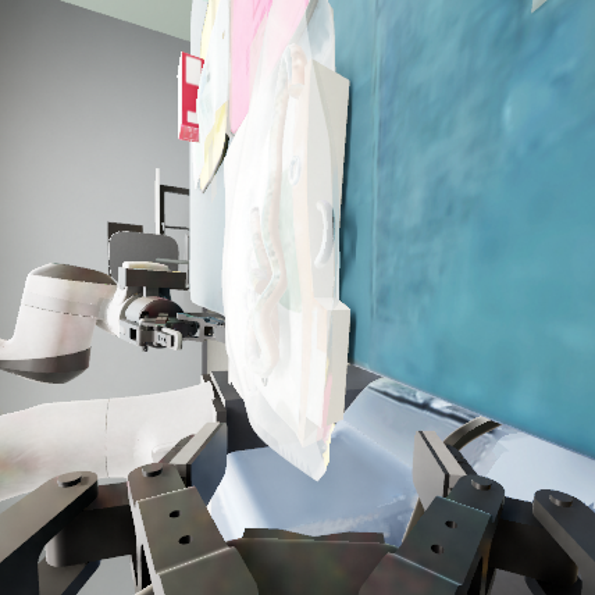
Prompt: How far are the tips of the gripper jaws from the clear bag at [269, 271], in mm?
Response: about 101 mm

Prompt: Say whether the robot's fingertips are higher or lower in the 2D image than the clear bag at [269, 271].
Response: lower

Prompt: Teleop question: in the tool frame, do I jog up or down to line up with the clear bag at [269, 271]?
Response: up

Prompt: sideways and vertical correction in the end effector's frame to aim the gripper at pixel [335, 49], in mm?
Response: 7 mm to the right / 193 mm up

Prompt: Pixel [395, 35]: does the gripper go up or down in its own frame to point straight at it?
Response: up

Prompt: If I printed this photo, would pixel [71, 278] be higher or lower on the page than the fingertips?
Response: higher

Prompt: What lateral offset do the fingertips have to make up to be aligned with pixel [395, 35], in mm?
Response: 31 mm to the right

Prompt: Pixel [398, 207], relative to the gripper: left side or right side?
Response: right

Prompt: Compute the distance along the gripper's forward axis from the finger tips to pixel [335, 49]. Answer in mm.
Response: about 79 mm

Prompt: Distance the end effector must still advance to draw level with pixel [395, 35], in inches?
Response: about 1.0 in

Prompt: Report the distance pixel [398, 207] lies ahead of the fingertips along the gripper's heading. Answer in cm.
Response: about 1.6 cm

